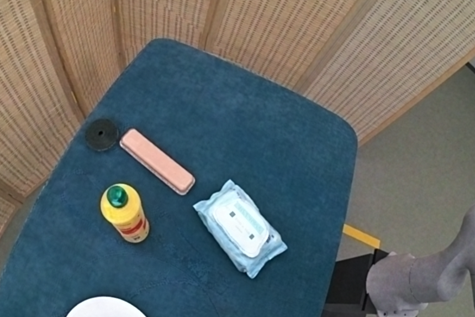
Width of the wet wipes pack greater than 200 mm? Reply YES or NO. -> NO
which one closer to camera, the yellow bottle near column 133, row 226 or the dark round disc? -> The nearer to the camera, of the yellow bottle near column 133, row 226 and the dark round disc, is the yellow bottle.
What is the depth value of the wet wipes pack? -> The wet wipes pack is at a depth of 540 mm.
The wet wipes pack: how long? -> At its longest, the wet wipes pack measures roughly 181 mm.
